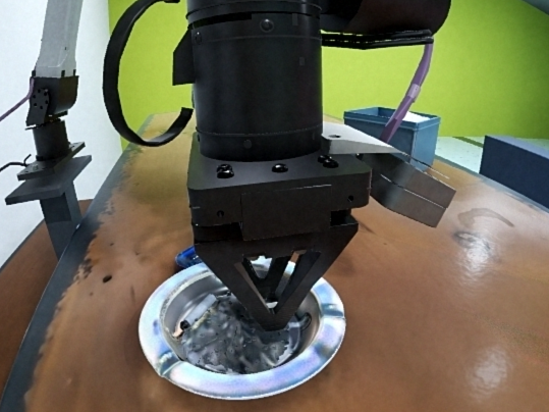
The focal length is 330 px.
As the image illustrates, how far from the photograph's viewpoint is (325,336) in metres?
0.160

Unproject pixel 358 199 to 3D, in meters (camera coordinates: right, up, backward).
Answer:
(0.029, 0.002, -0.114)

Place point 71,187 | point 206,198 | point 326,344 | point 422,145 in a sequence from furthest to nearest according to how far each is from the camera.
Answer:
point 71,187 → point 422,145 → point 326,344 → point 206,198

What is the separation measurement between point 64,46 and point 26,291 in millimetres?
605

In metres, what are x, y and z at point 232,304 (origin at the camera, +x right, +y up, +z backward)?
(-0.026, -0.062, -0.202)

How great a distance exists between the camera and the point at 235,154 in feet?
0.411

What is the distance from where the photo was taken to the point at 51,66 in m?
0.399

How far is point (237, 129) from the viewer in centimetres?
12.1

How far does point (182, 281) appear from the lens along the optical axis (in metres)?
0.204

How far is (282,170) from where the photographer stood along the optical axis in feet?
0.368

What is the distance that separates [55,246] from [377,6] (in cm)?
62.3

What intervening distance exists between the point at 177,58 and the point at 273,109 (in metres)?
0.046

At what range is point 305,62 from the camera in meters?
0.117

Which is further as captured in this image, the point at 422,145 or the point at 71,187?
the point at 71,187

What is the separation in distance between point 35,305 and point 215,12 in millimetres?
793

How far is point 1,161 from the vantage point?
92.5 centimetres

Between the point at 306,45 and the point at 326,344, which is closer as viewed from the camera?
the point at 306,45

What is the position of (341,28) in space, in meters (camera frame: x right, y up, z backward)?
(0.032, 0.083, -0.137)

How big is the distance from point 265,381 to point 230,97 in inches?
4.76

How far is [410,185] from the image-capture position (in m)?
0.142

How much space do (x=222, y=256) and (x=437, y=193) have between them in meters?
0.105

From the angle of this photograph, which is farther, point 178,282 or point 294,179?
point 178,282

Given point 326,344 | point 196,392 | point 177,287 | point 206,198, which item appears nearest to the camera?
point 206,198
